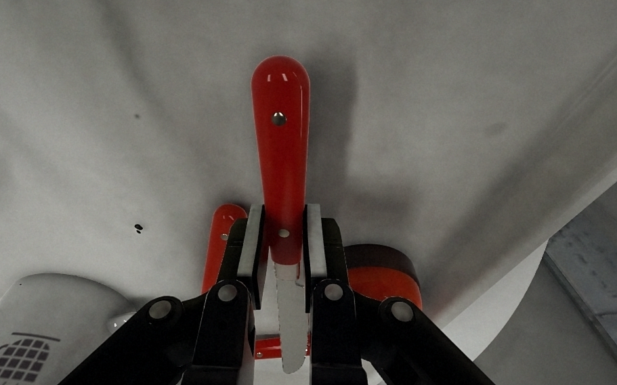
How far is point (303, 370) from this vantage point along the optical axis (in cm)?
28.7

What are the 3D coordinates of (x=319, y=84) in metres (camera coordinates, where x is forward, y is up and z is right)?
(0.121, 0.043, 0.004)

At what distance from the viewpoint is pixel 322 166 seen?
14.6 centimetres

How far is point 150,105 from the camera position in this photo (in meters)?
0.122

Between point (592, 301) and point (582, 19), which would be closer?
point (582, 19)

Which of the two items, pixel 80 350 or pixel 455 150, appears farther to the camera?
pixel 80 350

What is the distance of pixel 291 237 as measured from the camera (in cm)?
12.5

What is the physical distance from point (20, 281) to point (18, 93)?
133mm

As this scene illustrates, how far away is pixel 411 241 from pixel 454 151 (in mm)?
61

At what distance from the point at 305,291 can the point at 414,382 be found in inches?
1.50

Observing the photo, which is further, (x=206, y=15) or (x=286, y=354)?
(x=286, y=354)

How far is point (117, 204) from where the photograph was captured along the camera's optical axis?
0.507 ft

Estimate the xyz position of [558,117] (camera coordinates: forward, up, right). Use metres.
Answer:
(0.135, 0.032, 0.106)

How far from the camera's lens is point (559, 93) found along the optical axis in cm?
12.8

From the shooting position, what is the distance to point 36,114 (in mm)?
122

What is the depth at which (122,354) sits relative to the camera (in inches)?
2.96

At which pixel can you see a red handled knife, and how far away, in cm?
(278, 172), 10.4 cm

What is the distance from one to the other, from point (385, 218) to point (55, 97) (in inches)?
6.30
